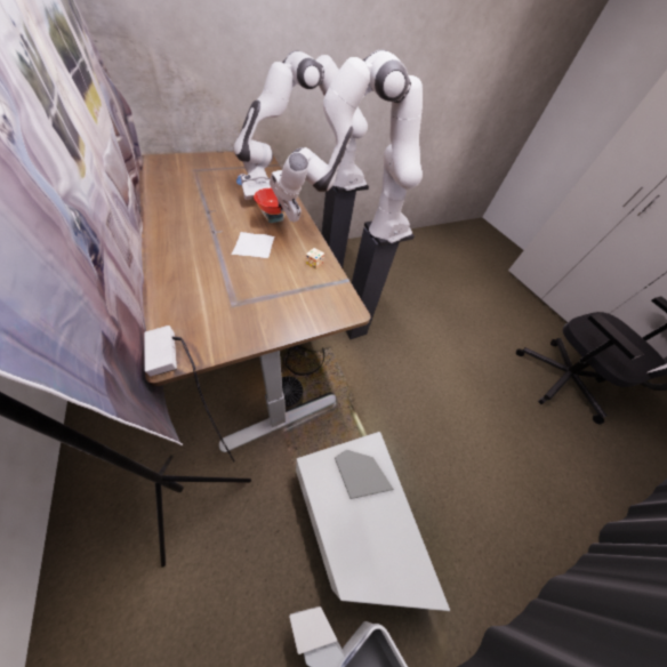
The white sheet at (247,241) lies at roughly 1.23 metres from the camera.
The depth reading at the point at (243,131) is 1.16 metres.
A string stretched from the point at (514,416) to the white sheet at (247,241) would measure 1.92 metres.
